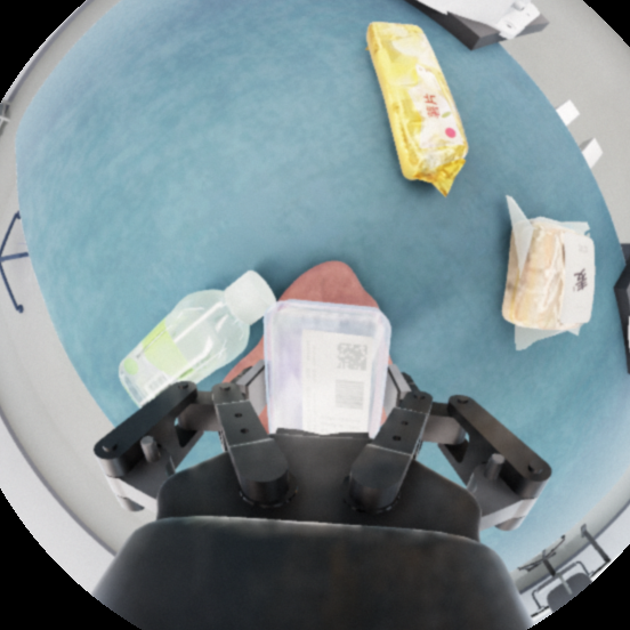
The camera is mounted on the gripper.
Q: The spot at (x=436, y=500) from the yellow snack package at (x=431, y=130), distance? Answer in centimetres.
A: 21
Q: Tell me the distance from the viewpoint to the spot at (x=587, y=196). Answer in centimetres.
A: 16
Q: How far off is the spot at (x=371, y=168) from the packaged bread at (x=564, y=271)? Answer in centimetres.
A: 17
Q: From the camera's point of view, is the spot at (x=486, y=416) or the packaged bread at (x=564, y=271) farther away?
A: packaged bread at (x=564, y=271)
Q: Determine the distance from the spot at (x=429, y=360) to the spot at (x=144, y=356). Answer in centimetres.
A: 23
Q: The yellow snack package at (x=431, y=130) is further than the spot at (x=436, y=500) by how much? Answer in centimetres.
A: 10
